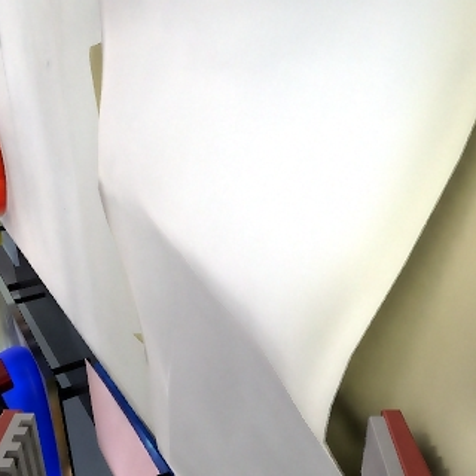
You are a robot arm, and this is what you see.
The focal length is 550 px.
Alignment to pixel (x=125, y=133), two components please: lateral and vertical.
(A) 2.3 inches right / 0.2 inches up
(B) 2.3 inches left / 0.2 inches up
B
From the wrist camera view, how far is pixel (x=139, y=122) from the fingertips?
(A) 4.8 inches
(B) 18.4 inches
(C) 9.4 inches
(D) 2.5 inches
C
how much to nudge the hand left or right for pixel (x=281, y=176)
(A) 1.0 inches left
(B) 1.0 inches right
B
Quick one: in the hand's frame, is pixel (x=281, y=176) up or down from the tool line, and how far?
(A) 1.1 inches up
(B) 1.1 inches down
A
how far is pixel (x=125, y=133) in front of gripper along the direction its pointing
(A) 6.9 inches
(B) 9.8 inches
B
